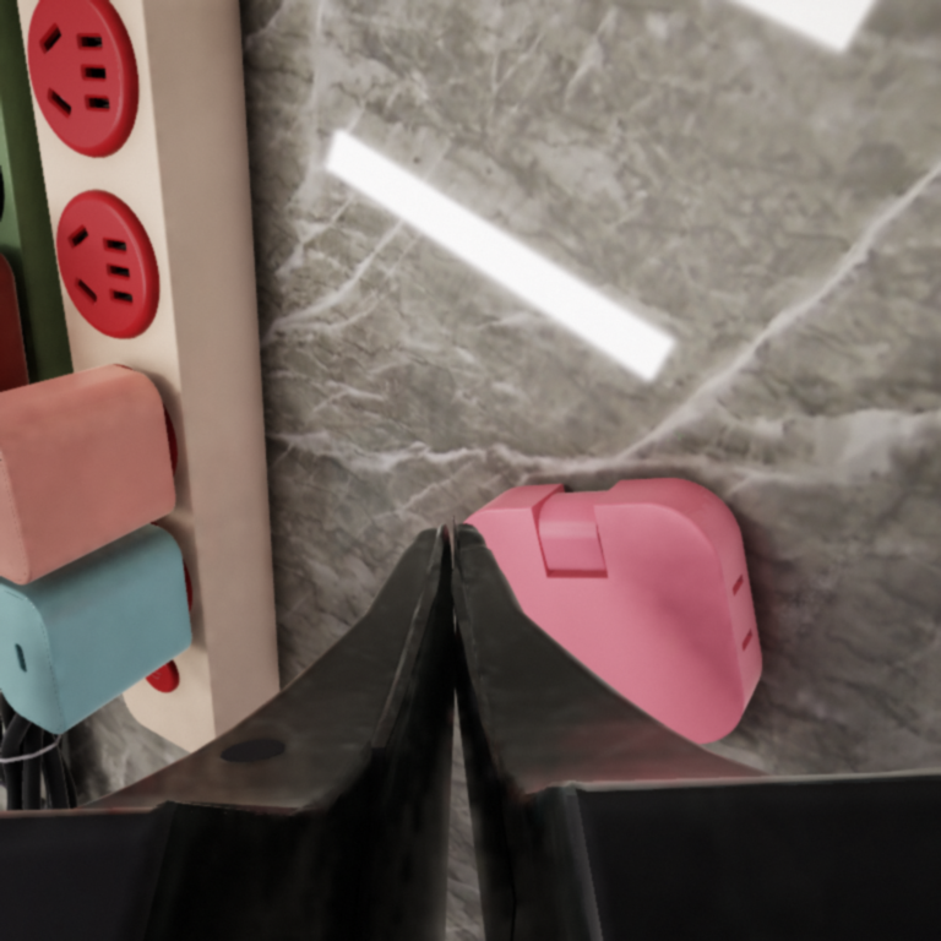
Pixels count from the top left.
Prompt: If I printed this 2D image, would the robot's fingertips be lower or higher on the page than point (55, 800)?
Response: In the 2D image, the robot's fingertips appear higher than point (55, 800).

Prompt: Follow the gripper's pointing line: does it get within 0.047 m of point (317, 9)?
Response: yes

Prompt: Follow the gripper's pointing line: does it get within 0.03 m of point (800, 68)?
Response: no

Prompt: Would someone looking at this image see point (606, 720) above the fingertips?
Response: No.

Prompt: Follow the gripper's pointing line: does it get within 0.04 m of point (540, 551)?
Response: no

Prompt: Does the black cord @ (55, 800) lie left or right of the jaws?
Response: Should be left.

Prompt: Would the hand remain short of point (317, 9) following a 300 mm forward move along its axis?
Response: no

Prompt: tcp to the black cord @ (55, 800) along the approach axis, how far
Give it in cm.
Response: 2.8 cm forward.

